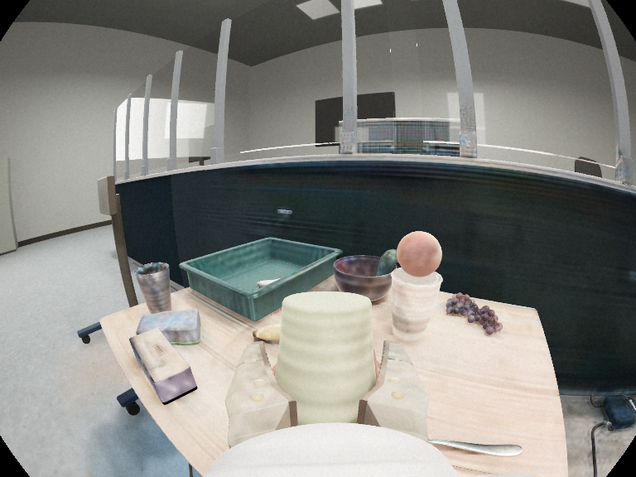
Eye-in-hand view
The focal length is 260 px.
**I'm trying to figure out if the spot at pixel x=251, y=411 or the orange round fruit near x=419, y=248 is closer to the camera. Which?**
The spot at pixel x=251, y=411

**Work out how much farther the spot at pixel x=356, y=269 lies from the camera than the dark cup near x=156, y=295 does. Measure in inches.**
7.8 inches

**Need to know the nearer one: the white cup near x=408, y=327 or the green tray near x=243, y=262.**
The white cup

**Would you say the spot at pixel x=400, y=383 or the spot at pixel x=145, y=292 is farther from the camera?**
The spot at pixel x=145, y=292

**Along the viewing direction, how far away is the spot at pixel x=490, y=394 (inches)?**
9.8 inches

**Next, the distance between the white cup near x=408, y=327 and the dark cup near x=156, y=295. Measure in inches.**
18.2 inches

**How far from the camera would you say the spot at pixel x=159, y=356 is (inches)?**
11.0 inches

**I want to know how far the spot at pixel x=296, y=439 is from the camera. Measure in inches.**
2.5 inches

